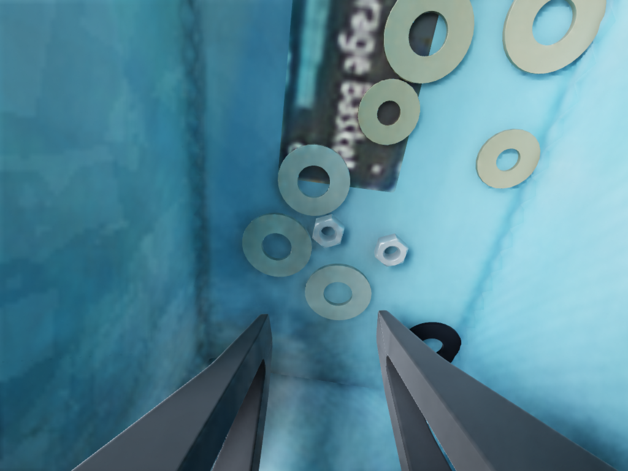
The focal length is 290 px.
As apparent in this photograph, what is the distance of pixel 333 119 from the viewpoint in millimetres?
88

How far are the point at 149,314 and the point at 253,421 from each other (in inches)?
1.73

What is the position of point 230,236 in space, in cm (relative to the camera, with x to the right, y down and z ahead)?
(-3.1, 0.0, 10.8)

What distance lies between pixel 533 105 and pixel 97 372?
0.444ft

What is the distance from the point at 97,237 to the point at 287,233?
0.181 feet

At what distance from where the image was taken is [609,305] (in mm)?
64

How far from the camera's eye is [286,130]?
91 millimetres

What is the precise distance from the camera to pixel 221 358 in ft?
0.23

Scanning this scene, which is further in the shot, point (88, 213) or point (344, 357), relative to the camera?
point (344, 357)

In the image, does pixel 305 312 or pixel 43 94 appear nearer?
pixel 43 94

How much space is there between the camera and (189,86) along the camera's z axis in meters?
0.09

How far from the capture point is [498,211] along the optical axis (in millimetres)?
96

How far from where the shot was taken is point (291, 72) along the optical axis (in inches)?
3.30

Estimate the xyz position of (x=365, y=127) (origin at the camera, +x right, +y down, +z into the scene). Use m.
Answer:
(0.015, -0.032, 0.087)

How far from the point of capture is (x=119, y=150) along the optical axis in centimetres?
6.5

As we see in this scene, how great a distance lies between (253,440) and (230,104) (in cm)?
9.7

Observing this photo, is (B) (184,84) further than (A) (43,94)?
Yes
